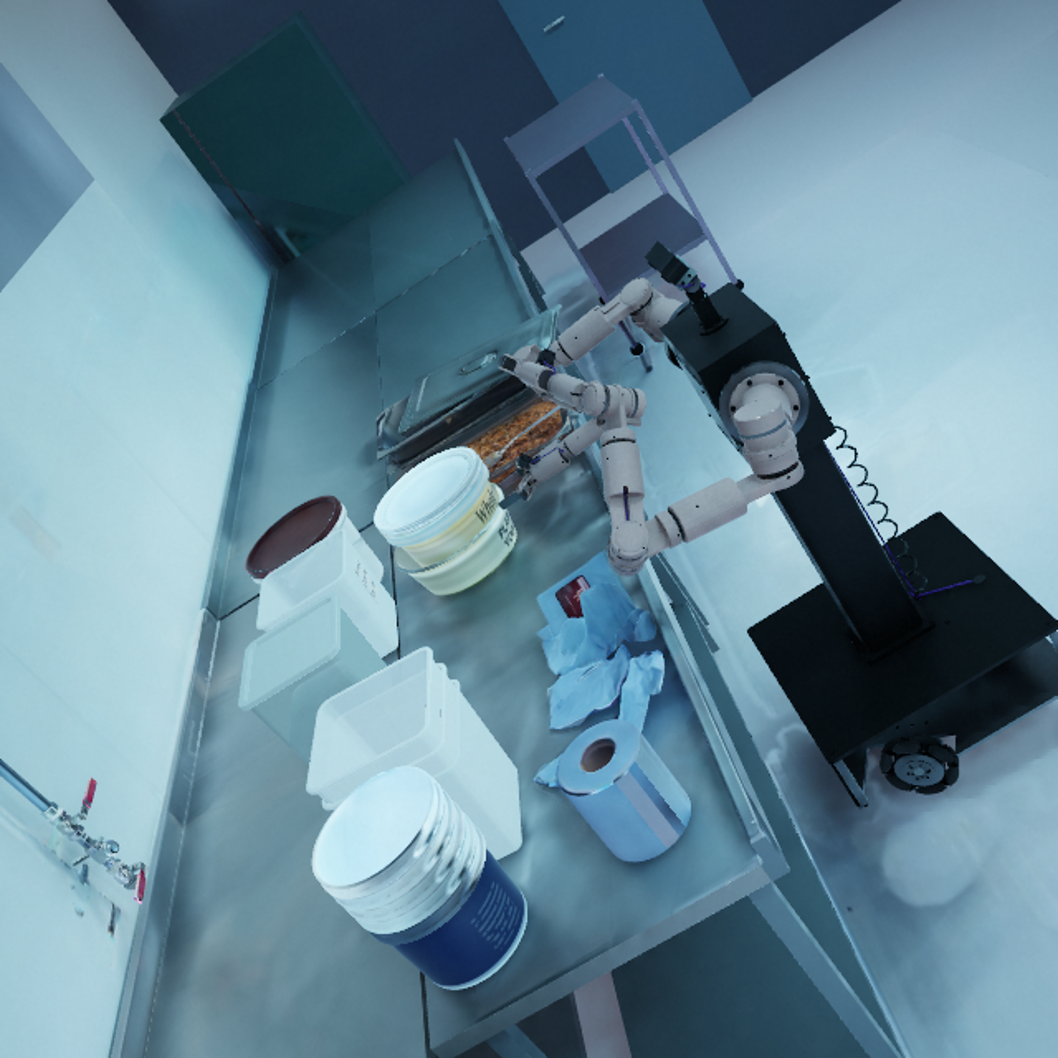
> need distance the low yogurt tub at (467,564) to the white square tub at (372,734)
about 0.69 m
> Figure out the length of the blue paper towel roll at (594,759).
about 0.22 m
> The blue paper towel roll at (594,759): how wide?
about 0.15 m
